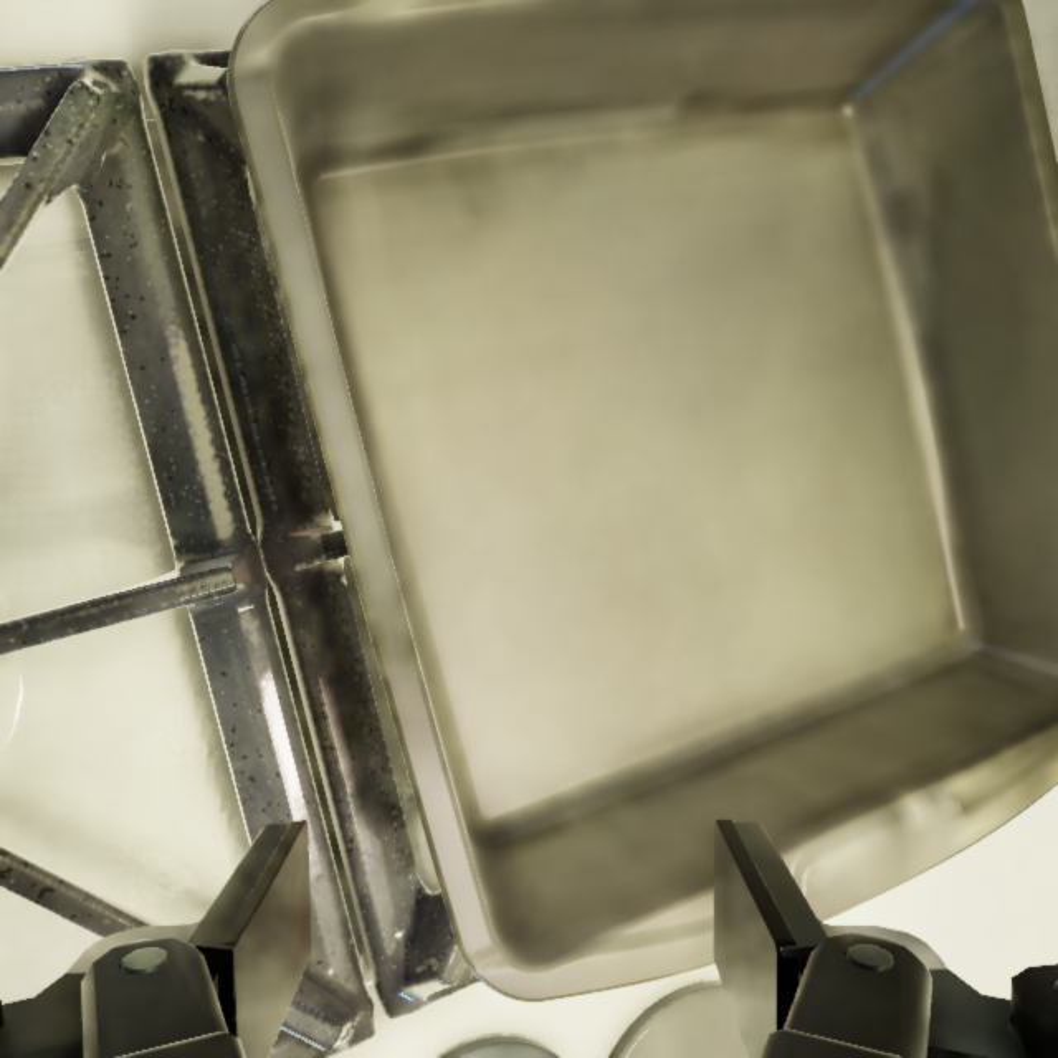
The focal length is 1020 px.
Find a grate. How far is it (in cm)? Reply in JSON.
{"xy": [399, 939], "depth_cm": 27.7}
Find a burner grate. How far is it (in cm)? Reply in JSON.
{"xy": [108, 138], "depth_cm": 25.0}
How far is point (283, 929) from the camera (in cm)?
13.2
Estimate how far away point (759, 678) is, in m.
0.298
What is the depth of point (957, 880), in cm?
36.5
